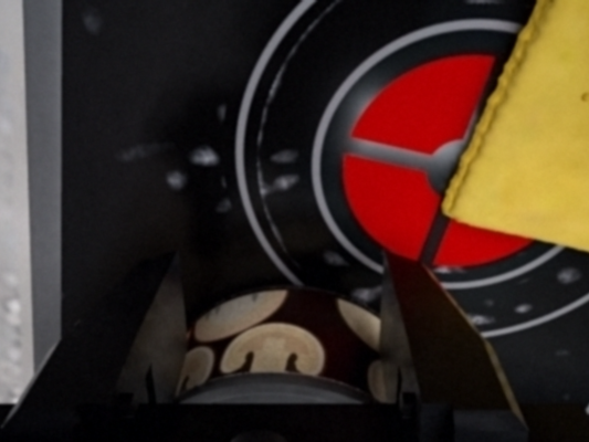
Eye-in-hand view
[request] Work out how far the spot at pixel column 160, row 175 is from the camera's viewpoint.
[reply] 5.5 inches
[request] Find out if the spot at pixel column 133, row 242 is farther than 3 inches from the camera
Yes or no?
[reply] yes
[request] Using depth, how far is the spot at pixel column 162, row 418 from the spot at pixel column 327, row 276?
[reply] 2.4 inches
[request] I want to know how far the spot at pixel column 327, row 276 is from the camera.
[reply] 5.9 inches
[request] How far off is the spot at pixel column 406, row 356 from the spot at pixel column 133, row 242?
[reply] 3.0 inches
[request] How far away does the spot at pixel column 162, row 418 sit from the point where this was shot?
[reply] 3.9 inches
